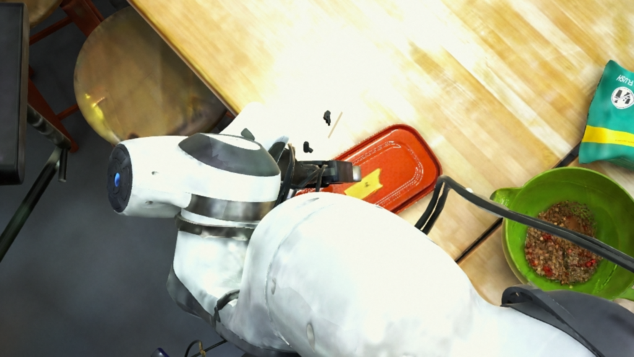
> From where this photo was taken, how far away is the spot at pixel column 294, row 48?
109.5 centimeters
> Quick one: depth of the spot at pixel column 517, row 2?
111.8 centimeters
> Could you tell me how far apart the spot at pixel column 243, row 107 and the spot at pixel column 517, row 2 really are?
46.8 centimeters
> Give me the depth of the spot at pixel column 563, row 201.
100.6 centimeters
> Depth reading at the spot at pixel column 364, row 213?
43.2 centimeters
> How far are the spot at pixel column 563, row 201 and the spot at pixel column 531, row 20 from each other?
30.0 centimeters
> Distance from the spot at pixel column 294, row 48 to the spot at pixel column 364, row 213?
70.3 centimeters
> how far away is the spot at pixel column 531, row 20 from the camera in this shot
110.9 centimeters
